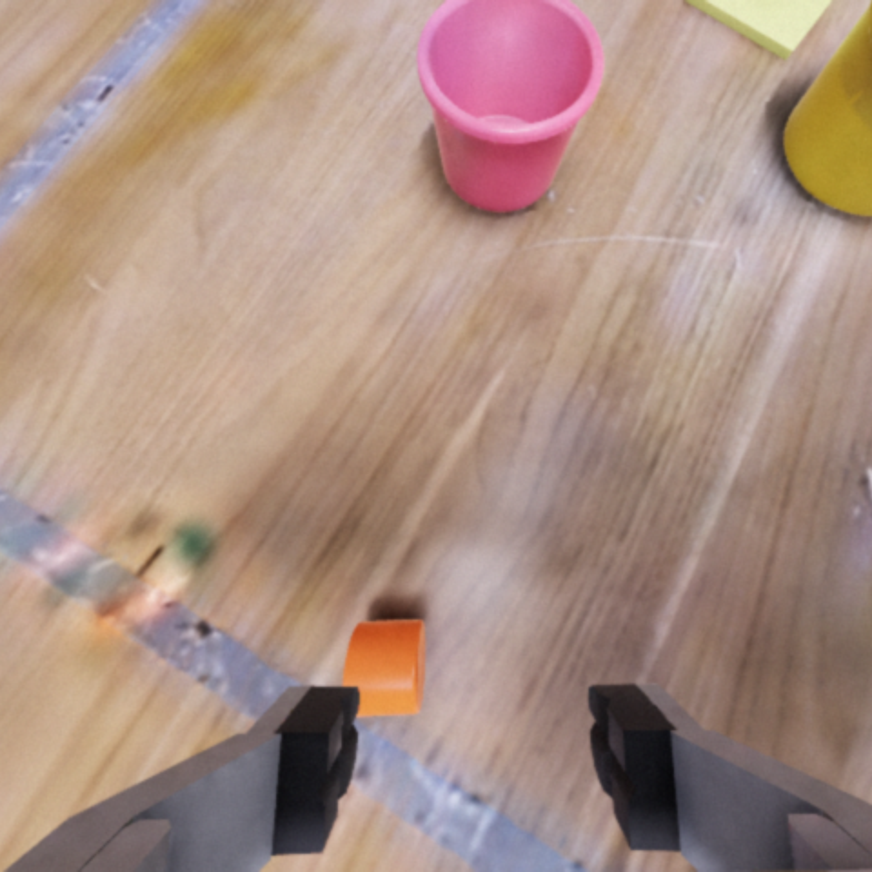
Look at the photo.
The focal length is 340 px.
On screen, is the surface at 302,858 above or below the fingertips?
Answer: Below
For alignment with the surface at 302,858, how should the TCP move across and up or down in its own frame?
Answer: Left: 6.0 centimetres, down: 8.0 centimetres
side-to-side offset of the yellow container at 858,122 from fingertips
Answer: Right: 15.7 centimetres
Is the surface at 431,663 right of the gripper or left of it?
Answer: Left
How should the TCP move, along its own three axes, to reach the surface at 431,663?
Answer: Left: 1.5 centimetres, down: 1.7 centimetres, forward: 5.9 centimetres
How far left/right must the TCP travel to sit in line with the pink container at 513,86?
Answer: Right: 2.0 centimetres
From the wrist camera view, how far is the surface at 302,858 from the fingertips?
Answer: 11.7 centimetres
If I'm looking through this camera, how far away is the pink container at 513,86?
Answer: 15.4 centimetres
